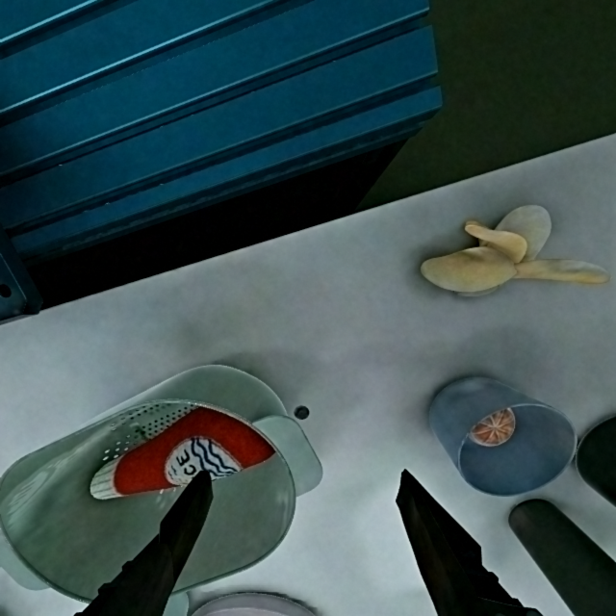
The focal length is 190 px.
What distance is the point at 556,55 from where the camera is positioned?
63.3cm

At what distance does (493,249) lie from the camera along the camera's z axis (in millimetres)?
176

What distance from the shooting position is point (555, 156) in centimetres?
18.8

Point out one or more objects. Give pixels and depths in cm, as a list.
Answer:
- peeled banana [531, 222]: 16.6 cm
- blue-grey container [529, 456]: 21.4 cm

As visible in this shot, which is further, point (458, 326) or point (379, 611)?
point (379, 611)

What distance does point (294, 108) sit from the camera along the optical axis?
183mm

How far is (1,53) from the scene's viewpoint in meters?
0.184

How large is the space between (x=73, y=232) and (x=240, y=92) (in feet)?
0.743

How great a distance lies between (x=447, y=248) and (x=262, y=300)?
0.208 meters

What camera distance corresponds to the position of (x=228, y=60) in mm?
176

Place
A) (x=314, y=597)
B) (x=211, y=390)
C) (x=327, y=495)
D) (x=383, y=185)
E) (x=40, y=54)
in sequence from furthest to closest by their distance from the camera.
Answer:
(x=383, y=185) → (x=314, y=597) → (x=327, y=495) → (x=40, y=54) → (x=211, y=390)

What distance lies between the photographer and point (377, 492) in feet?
0.900

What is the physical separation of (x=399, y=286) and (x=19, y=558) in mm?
435

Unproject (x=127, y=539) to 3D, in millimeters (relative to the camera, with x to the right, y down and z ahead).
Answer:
(-201, 257, 216)

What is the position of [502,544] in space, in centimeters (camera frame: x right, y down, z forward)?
(29.2, 35.4, 29.1)

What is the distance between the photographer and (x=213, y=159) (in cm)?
20.3

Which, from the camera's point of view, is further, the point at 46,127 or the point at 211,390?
the point at 46,127

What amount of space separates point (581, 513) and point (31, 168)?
2.677 ft
